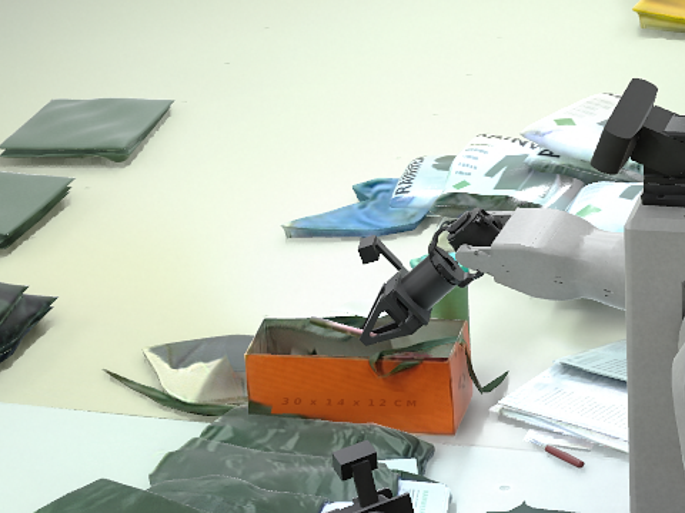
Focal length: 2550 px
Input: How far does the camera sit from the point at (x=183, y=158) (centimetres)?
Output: 476
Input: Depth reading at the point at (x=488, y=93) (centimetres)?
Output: 501
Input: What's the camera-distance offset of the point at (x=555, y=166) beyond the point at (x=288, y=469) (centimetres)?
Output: 73
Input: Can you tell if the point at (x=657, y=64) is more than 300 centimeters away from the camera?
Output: yes
